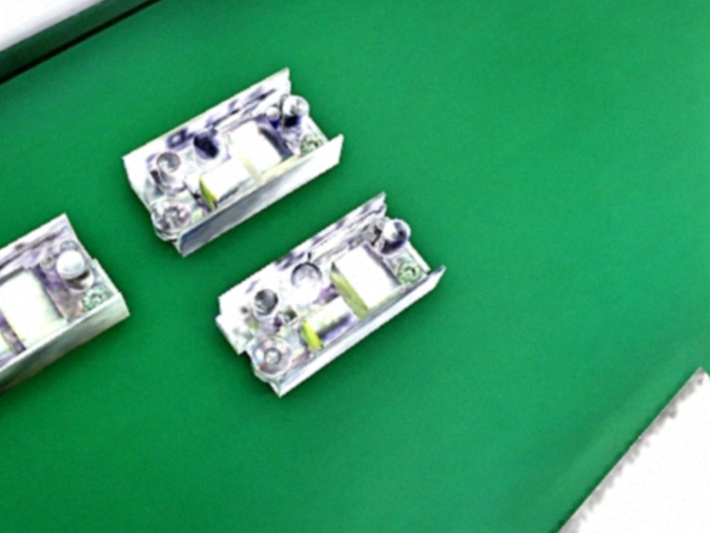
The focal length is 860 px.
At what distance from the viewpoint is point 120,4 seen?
48.8 centimetres

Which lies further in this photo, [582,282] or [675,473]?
[582,282]

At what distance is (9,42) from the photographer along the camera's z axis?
0.47 m

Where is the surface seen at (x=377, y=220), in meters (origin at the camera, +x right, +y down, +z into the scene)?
(0.012, -0.024, 0.452)

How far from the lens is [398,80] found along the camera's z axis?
49.8cm

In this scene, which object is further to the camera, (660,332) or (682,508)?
(660,332)

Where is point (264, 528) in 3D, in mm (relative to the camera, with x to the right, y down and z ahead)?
(-42, 120, 402)

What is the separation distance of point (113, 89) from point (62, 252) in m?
0.11

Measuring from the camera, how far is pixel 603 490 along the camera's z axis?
1.364ft

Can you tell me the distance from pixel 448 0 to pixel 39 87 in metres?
0.24

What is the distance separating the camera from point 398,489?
0.41 meters

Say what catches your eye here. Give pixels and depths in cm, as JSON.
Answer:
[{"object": "electronic module", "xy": [40, 319], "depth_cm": 39.4}]

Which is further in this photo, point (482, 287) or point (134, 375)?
point (482, 287)

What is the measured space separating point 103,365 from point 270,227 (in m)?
0.11

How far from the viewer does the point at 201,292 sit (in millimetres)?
439

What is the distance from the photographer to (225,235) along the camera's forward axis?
1.481ft

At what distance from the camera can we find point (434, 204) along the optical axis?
472 millimetres

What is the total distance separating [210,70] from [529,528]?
0.977 ft
